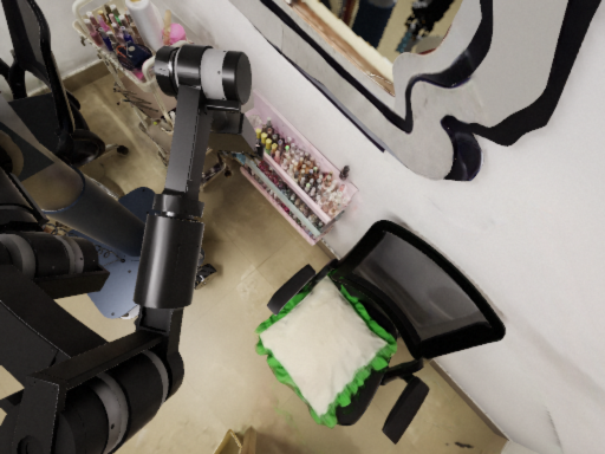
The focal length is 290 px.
Query: How far does the black office chair at <391, 271> lie from the point of view of this shot?
Result: Roughly 100.5 centimetres.
Query: what is distance of the spot at pixel <379, 335> to the camera
Result: Roughly 121.2 centimetres.
Query: Range to the spot at pixel <130, 302>?
Result: Roughly 128.2 centimetres.
Query: For this image, determine the depth of the spot at pixel <228, 150>.
Result: Roughly 60.2 centimetres.
Query: Estimate how far from the lens the cream cushion at <332, 365> is.
Result: Roughly 110.0 centimetres.
